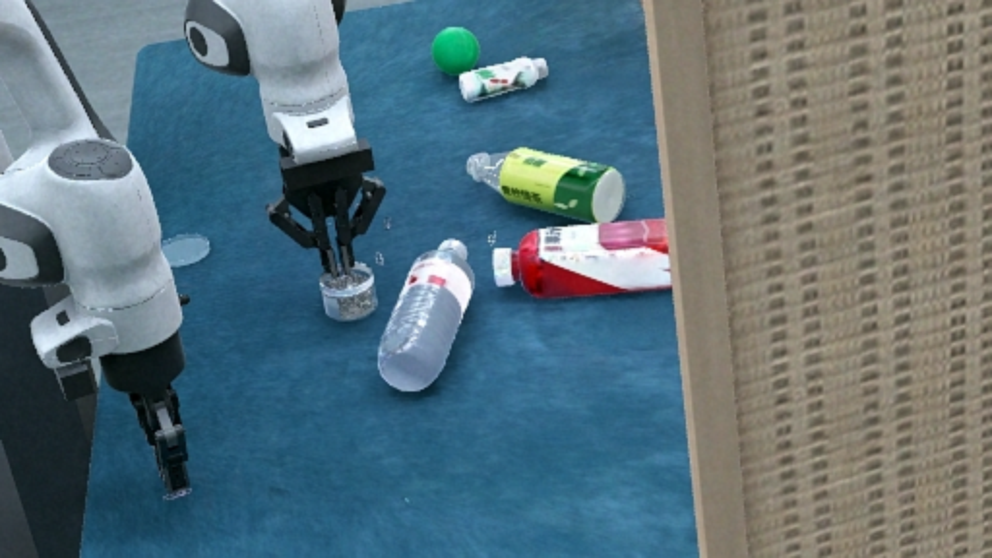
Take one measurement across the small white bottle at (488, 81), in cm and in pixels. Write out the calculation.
True span ≈ 10.0 cm
Endpoints: (461, 89), (536, 69)
Span in pixels = √((536 - 461)² + (89 - 69)²) = 78 px
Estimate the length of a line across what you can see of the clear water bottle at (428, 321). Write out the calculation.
True span ≈ 6.7 cm
Endpoints: (395, 307), (456, 333)
Span in pixels = √((456 - 395)² + (333 - 307)²) = 66 px
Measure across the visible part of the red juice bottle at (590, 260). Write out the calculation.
True span ≈ 7.4 cm
Endpoints: (587, 224), (593, 294)
Span in pixels = √((593 - 587)² + (294 - 224)²) = 70 px
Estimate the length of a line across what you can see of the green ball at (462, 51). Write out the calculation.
True span ≈ 6.2 cm
Endpoints: (432, 51), (480, 51)
Span in pixels = 480 - 432 = 48 px
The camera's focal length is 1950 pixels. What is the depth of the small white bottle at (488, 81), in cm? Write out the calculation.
Depth = focal length · true span / span in pixels = 1950 · 10.0 / 78 = 250.0 cm
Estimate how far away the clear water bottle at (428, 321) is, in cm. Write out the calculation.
Depth = focal length · true span / span in pixels = 1950 · 6.7 / 66 = 198.0 cm
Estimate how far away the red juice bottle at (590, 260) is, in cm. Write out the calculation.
Depth = focal length · true span / span in pixels = 1950 · 7.4 / 70 = 206.1 cm
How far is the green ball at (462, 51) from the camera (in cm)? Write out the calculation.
Depth = focal length · true span / span in pixels = 1950 · 6.2 / 48 = 251.9 cm
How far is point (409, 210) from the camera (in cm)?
227.0
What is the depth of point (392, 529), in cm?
176.5
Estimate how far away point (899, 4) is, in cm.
111.9
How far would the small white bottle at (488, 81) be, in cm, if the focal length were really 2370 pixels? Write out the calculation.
Depth = focal length · true span / span in pixels = 2370 · 10.0 / 78 = 303.8 cm
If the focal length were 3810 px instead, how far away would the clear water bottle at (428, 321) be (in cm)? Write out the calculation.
Depth = focal length · true span / span in pixels = 3810 · 6.7 / 66 = 386.8 cm
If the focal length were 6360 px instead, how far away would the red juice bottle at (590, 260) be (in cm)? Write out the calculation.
Depth = focal length · true span / span in pixels = 6360 · 7.4 / 70 = 672.3 cm
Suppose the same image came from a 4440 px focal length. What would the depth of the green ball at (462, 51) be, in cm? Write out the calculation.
Depth = focal length · true span / span in pixels = 4440 · 6.2 / 48 = 573.5 cm
